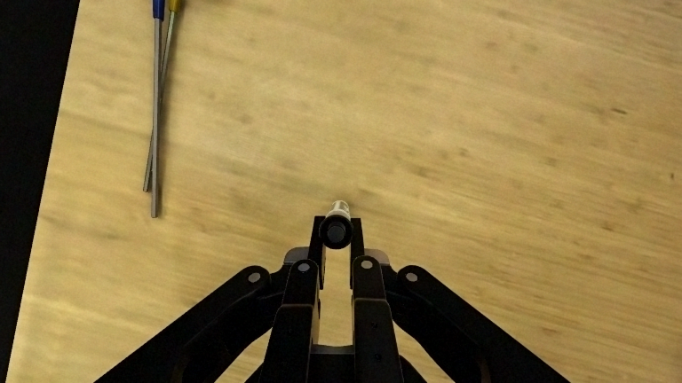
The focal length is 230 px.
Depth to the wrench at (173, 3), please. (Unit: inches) Looks like 8.8 inches.
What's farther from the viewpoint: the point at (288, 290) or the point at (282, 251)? The farther one is the point at (282, 251).
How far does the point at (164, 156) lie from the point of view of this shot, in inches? The point at (164, 156) sits about 9.6 inches away.
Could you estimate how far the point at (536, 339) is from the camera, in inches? I'd say 9.9 inches.
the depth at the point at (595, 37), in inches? It's 9.1 inches away.
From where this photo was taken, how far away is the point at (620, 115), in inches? Roughly 9.2 inches.
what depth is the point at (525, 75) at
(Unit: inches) Depth: 9.2 inches.
